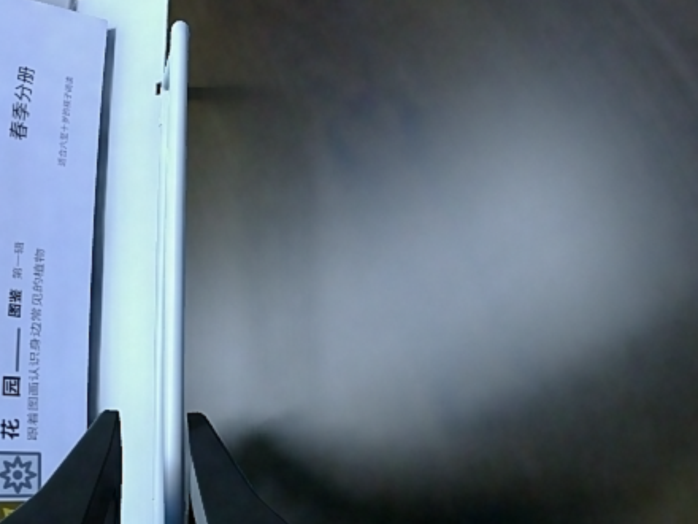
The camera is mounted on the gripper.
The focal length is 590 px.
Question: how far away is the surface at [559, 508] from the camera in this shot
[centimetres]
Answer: about 11.7 cm

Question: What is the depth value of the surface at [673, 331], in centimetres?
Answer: about 11.7 cm

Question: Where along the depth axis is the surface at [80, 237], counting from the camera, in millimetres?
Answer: about 142 mm

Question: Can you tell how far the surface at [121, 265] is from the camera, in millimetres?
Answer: about 147 mm

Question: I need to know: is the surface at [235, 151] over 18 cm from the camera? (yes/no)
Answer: no

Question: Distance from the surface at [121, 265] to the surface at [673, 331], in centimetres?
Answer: about 13.5 cm

